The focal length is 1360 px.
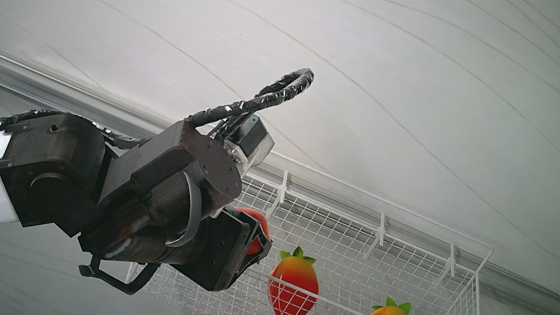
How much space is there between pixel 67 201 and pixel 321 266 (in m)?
0.545

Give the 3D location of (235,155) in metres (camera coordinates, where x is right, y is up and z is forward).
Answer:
(-0.038, 0.002, 1.143)

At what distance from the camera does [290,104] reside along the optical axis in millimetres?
1408

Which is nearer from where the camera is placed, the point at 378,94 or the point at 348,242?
the point at 378,94

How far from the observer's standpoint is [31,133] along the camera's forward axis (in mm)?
1061

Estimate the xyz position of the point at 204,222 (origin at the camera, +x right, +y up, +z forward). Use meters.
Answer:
(-0.063, -0.054, 1.139)

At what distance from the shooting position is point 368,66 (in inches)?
54.08

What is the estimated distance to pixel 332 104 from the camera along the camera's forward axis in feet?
4.604

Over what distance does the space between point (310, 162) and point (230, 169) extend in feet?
1.273

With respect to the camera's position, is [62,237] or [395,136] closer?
[395,136]

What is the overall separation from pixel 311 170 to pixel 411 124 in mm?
122

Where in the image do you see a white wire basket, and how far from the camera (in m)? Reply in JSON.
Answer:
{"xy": [378, 233], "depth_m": 1.441}

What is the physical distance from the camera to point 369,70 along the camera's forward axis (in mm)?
1376

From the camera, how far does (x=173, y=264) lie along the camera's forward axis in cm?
116.5

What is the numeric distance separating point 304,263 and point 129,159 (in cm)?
38.0

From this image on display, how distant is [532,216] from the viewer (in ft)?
4.791

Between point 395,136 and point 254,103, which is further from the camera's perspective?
point 395,136

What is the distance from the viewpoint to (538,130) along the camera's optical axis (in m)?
1.399
